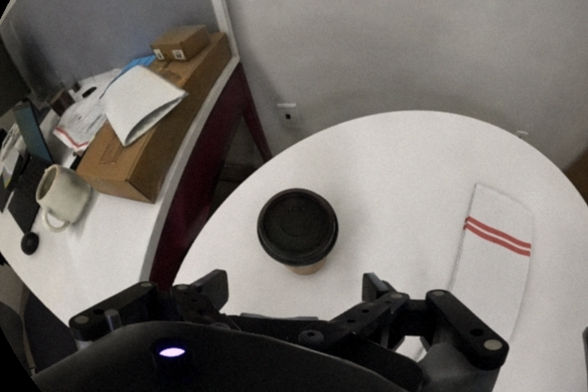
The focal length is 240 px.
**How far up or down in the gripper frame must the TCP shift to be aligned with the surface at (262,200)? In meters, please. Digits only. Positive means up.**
0.055

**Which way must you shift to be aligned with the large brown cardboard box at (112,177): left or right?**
left

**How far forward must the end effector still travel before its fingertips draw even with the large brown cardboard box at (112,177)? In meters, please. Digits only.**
0.130

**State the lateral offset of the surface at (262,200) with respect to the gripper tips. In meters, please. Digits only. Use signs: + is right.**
-0.065

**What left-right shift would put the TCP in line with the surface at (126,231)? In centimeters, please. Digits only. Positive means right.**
-31.7

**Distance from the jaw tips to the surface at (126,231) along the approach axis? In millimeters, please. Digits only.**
176

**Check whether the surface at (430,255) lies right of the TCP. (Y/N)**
Y

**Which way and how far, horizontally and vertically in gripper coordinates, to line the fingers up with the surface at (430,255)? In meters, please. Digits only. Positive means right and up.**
[0.173, -0.024]

